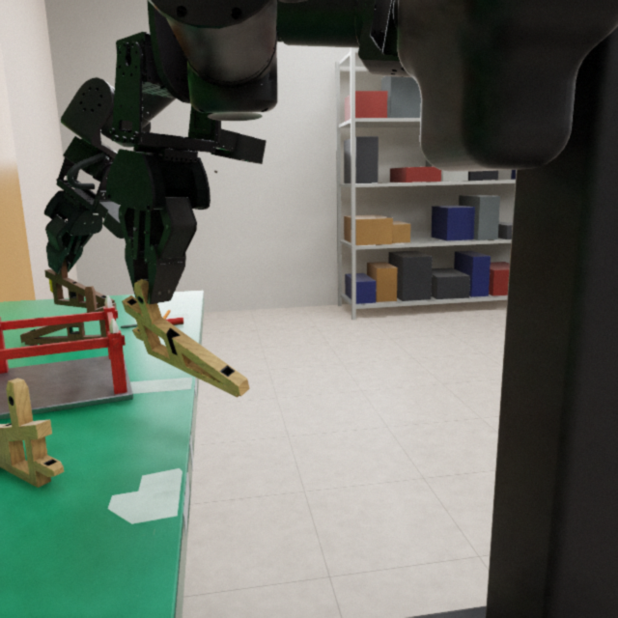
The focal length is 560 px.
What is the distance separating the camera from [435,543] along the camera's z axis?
1.71 metres

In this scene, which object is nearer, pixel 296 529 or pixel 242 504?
pixel 296 529

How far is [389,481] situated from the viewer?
2.06m

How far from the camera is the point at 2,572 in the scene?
41.1 centimetres

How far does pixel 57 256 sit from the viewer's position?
1047mm

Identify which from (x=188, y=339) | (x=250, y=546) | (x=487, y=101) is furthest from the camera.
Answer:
(x=250, y=546)

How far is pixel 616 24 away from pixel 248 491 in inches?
72.40

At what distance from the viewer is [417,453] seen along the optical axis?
7.434 ft

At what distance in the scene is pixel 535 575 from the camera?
2.368 feet

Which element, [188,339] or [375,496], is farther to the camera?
[375,496]

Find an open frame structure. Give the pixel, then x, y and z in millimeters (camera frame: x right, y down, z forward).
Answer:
(42, 384), at (-365, 104, 762)

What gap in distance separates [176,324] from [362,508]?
3.692 feet

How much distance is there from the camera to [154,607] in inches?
14.71

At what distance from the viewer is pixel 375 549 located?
1685 mm

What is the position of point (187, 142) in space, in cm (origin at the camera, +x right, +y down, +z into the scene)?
(-12.0, -16.5, 55.1)

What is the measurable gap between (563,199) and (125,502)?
55.3 centimetres

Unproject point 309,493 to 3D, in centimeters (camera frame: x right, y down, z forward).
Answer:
(0.2, 66.1, 199.2)

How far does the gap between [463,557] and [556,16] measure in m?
1.54
